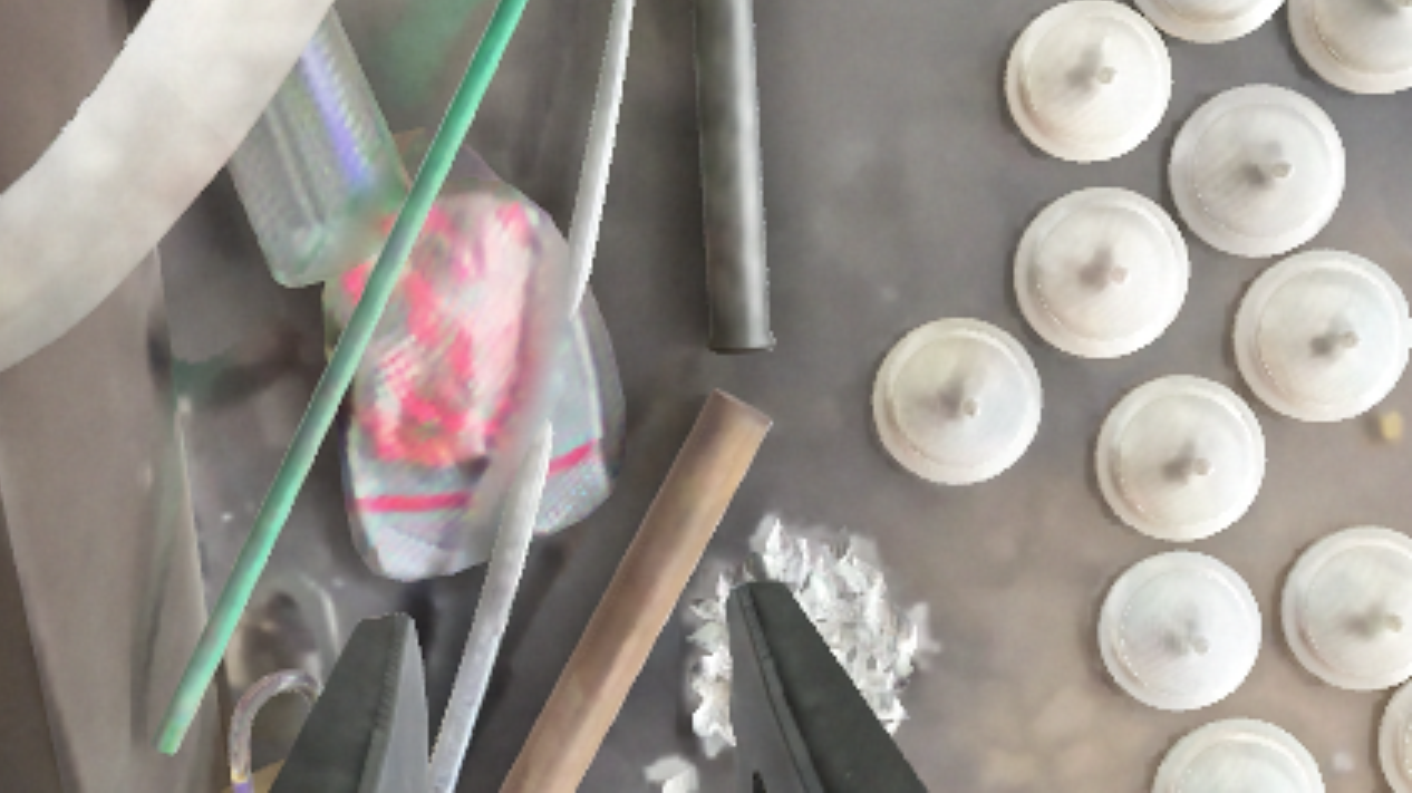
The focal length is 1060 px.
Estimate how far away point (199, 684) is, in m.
0.150
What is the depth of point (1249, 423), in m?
0.179
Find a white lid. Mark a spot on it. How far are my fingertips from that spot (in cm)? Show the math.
Where the fingertips would meet: pixel (573, 634), depth ≈ 10.0 cm
White lid: pixel (1145, 637), depth ≈ 17.8 cm
Ahead = object depth − fingertip depth = 17.8 − 10.0 = 7.8 cm
Right of the fingertips ≈ 9.7 cm
Down from the fingertips ≈ 2.8 cm
Straight-line distance = √(ahead² + right² + down²) = √(7.8² + 9.7² + 2.8²) = 12.8 cm
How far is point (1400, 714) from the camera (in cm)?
18.1
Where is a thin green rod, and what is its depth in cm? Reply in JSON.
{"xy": [506, 18], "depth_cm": 16.4}
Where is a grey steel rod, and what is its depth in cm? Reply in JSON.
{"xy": [737, 276], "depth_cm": 17.0}
